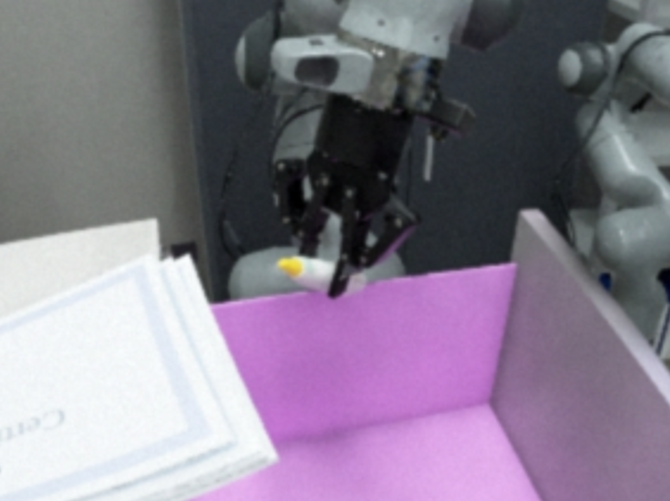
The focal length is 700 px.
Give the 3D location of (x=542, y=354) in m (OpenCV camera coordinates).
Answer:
(0.230, 0.112, 0.738)

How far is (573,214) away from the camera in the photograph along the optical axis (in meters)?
2.083

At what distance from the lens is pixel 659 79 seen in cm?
104.5

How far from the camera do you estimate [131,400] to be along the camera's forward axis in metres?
0.390

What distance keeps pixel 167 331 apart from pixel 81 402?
72mm

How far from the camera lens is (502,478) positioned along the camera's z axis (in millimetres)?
798

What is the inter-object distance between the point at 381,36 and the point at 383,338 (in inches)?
15.50

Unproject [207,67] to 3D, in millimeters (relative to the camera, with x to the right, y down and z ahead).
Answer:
(-246, -359, 1314)

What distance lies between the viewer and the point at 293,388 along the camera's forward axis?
0.798 meters

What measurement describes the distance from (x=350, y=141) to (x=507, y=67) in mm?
1056

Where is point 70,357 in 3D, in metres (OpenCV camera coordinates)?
(-0.177, 0.067, 0.437)

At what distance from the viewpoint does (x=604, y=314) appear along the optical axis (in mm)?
611

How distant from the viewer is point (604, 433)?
2.037ft

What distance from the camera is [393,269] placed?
0.977 m

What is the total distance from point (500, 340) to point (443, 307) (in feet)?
0.352

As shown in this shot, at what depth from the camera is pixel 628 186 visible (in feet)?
3.817
